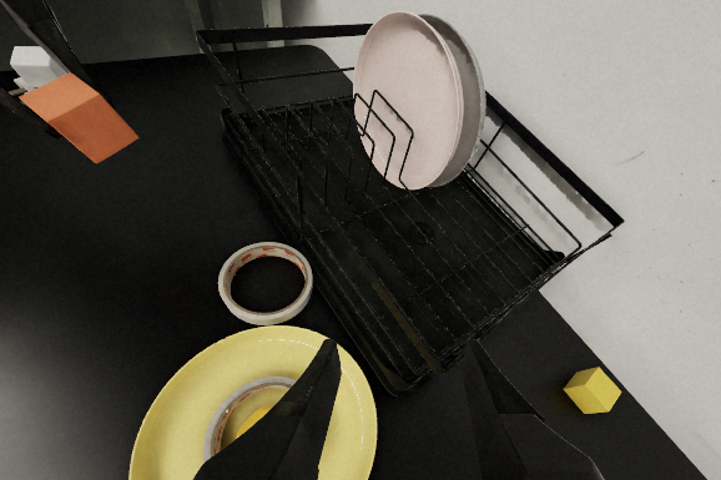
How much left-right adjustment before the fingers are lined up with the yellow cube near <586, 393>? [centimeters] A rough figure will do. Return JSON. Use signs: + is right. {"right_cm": 21}
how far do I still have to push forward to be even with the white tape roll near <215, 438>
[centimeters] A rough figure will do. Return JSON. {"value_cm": 3}
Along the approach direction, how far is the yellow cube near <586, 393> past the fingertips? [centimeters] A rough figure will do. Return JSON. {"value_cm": 11}
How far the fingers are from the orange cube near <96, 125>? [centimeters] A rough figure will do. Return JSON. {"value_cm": 26}
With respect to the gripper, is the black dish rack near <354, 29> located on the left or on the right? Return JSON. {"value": "left"}
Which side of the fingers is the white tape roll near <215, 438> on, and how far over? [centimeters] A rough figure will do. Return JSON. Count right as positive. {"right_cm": -14}
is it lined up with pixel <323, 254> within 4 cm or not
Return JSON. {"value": false}
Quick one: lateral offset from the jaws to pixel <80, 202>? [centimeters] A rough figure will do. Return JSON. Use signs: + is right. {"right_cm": -34}
